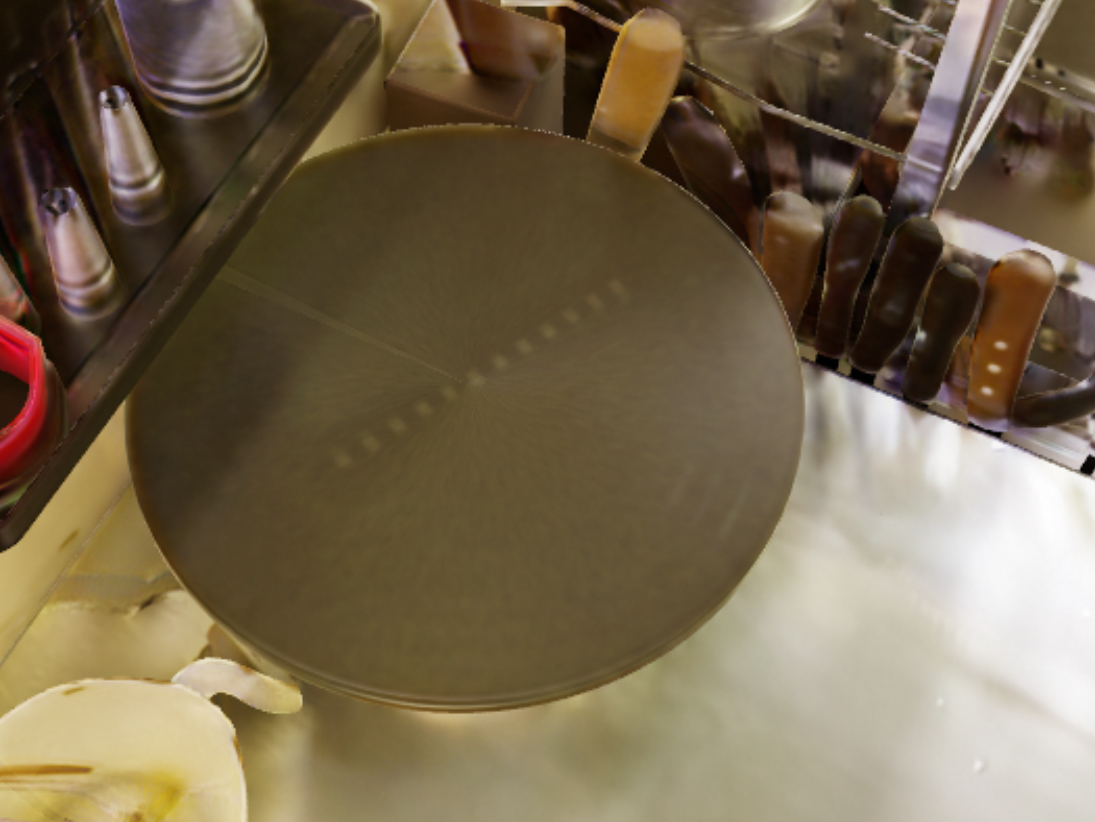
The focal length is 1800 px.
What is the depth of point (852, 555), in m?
0.901
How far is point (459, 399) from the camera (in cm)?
78.8
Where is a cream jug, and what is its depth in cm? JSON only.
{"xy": [82, 747], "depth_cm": 80.0}
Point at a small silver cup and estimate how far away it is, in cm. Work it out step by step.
Position in the image: (217, 23)
Edge pixels: (121, 24), (260, 1)
Span in pixels = √((260 − 121)² + (24 − 1)²) = 141 px
Physical span ≈ 4.8 cm
Distance = focal length × physical span / span in pixels = 1800 × 4.8 / 141 = 61.3 cm
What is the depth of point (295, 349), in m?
0.799
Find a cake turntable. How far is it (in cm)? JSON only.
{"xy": [493, 533], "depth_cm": 75.5}
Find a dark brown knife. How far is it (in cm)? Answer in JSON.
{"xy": [918, 238], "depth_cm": 86.1}
